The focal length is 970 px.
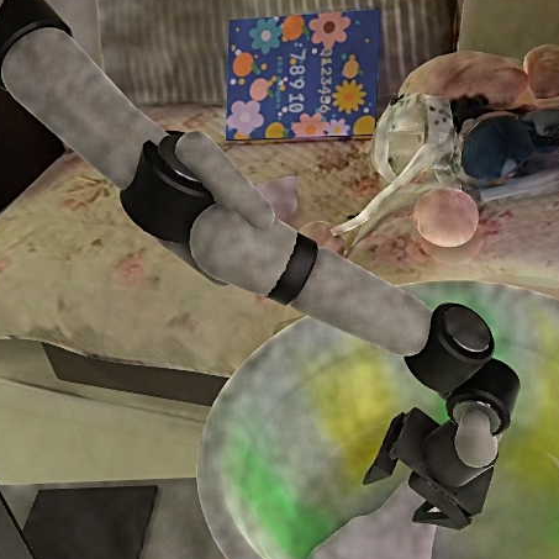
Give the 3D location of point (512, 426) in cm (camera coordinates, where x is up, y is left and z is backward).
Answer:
(-17.6, -28.1, -120.2)

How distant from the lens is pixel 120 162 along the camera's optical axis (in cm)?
83.7

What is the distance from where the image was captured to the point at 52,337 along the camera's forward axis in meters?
1.73

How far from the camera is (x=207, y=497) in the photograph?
1.00m

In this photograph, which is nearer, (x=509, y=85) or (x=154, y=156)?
(x=154, y=156)

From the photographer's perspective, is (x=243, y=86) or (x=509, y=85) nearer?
(x=509, y=85)

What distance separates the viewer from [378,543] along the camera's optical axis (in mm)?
1095

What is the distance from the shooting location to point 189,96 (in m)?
2.00

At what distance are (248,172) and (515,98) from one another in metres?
0.52

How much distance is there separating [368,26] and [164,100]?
1.648ft

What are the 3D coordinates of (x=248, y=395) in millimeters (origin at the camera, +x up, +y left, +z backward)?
(-134, 36, -1133)

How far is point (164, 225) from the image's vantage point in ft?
2.75

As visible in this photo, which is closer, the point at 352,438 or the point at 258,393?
the point at 258,393

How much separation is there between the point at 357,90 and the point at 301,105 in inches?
4.20

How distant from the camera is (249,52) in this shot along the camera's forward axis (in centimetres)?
182.6

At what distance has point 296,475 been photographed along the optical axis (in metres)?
1.18

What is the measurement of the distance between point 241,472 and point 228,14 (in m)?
1.08
